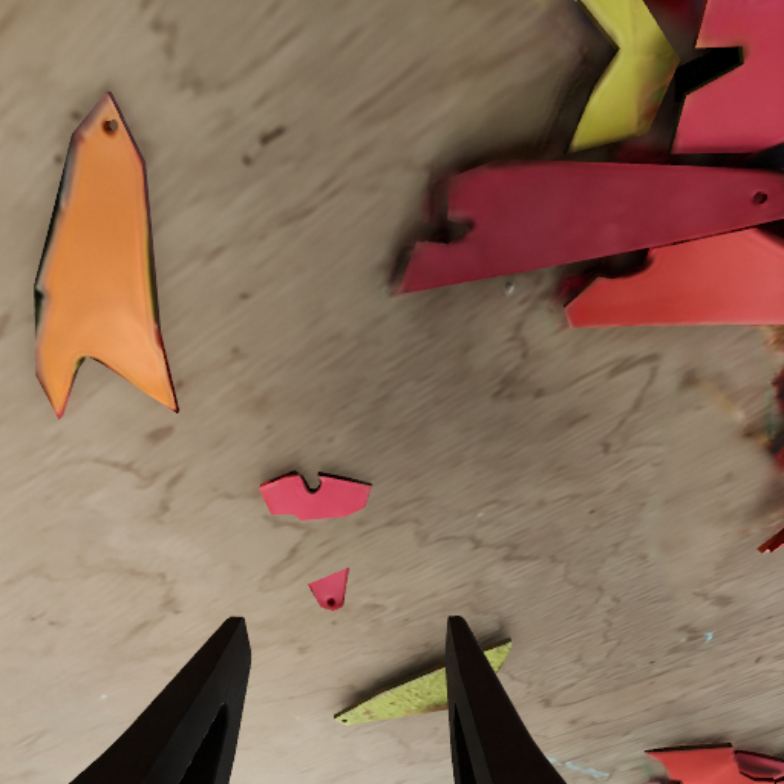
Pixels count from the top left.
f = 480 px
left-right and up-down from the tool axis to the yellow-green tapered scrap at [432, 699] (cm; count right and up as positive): [2.5, -9.6]
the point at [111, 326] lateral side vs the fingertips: left
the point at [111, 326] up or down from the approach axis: up
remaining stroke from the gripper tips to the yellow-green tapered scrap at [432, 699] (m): 0.044
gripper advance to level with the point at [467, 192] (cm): 4.3
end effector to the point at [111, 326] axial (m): 0.046
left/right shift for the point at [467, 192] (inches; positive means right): 1.0
